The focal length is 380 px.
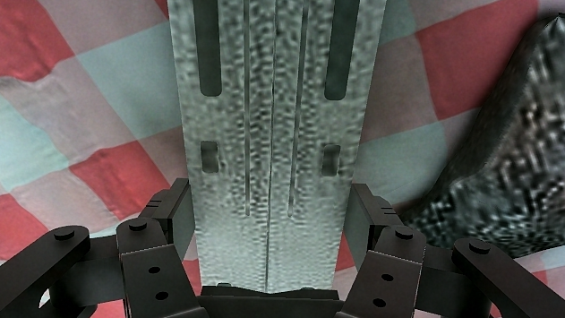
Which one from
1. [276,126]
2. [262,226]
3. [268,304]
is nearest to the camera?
[268,304]

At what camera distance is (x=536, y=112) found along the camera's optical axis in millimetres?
139

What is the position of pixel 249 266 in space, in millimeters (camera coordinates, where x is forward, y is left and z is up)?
(171, 15, -47)

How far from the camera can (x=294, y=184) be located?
0.143 m

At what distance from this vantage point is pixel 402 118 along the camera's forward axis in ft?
0.534

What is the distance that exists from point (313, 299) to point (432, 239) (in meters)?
0.121

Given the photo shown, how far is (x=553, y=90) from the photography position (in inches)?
5.33

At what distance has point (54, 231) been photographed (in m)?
0.104

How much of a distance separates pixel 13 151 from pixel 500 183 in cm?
20.8

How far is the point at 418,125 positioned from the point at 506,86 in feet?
0.114

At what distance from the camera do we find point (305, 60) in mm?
114

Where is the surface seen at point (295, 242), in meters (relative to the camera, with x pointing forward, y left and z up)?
(0.162, -0.005, -0.035)

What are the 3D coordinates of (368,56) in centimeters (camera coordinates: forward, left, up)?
(11.3, -2.5, 3.0)

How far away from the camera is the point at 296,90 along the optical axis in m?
0.120

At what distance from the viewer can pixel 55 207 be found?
18.9cm

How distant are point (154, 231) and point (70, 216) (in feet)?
0.373

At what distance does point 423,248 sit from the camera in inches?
4.14

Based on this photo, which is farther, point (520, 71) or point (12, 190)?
point (12, 190)

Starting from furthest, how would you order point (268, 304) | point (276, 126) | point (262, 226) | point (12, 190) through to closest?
point (12, 190) > point (262, 226) > point (276, 126) > point (268, 304)

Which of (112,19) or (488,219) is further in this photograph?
(488,219)

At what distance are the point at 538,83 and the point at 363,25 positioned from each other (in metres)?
0.073

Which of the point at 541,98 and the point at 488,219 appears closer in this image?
the point at 541,98

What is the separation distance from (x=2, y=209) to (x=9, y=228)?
1.4 cm
